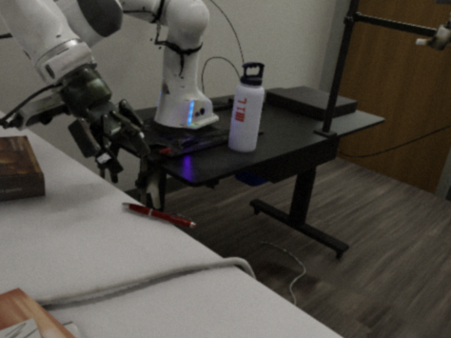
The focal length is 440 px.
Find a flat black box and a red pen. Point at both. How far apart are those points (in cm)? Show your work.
Flat black box: at (318, 99), depth ≈ 191.8 cm
Red pen: at (130, 206), depth ≈ 73.7 cm
Gap across the image ≈ 70.5 cm
Depth gap = 191.8 − 73.7 = 118.1 cm
Total distance = √(gap across the image² + depth gap²) = √(70.5² + 118.1²) = 137.5 cm
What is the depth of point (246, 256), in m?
2.158
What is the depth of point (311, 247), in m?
2.300
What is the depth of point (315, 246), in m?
2.313
